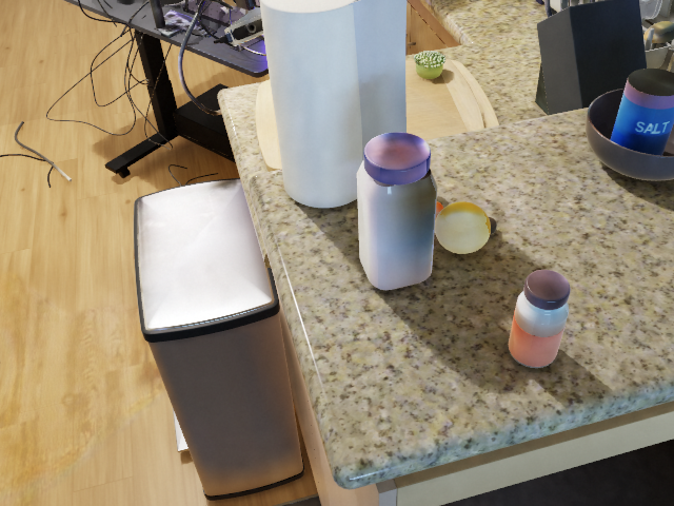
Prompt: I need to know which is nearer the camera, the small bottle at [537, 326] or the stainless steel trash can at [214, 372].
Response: small bottle

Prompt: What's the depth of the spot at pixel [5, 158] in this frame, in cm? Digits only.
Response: 276

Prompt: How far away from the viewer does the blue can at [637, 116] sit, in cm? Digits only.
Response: 89

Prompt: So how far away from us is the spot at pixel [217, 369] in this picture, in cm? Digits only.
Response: 130

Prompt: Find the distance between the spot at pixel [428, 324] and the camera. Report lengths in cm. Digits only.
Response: 77

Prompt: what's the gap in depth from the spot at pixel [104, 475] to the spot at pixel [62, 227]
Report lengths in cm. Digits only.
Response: 72

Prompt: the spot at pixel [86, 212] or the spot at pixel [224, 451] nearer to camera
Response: spot at pixel [224, 451]

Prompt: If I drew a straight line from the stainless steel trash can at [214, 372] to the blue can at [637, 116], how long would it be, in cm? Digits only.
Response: 86

